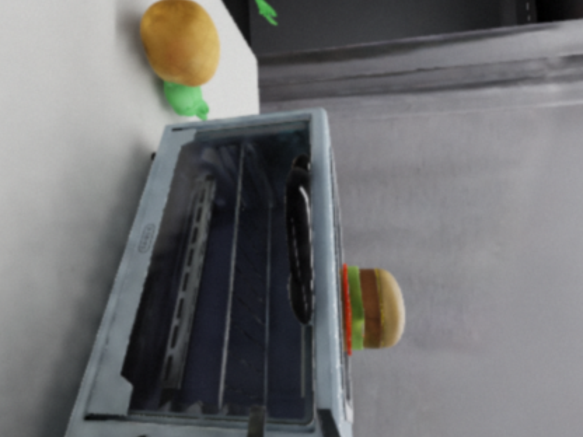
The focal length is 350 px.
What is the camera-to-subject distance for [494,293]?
1.128 meters

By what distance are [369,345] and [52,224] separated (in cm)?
26.6

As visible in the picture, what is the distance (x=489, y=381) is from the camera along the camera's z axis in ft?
3.740

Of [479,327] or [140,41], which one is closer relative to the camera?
[140,41]

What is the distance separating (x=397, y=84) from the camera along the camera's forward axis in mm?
1140

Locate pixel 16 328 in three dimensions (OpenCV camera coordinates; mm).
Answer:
(-177, 68, 226)

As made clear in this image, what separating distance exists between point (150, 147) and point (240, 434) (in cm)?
29.5

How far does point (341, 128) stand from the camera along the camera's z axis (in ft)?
3.862

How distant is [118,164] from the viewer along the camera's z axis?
327 mm

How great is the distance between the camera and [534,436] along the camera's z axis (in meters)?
1.129

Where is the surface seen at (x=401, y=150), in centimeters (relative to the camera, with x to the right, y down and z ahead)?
(35.5, -23.2, 115.0)

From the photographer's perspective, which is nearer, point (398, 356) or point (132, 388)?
point (132, 388)

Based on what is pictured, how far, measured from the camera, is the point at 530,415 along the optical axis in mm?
1128

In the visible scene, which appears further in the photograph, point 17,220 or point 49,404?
point 49,404

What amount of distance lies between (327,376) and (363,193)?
3.250 ft

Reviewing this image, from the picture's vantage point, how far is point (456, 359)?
1.151m

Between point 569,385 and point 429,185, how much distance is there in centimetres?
68.4
